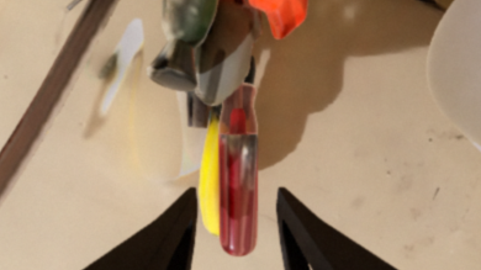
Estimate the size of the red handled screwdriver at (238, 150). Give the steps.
True size ≈ 8.1 cm
Edges: (238, 87), (238, 256)
Size in pixels = 256 − 87 = 169 px
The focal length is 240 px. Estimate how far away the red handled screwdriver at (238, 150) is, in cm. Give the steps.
Depth = focal length × true size ÷ size in pixels = 240 × 8.1 ÷ 169 = 11.5 cm
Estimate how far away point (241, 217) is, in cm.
11.5
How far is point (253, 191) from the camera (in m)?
0.116
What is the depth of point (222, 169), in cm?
11.7
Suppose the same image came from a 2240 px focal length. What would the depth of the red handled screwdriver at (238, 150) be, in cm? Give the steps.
Depth = focal length × true size ÷ size in pixels = 2240 × 8.1 ÷ 169 = 107.4 cm
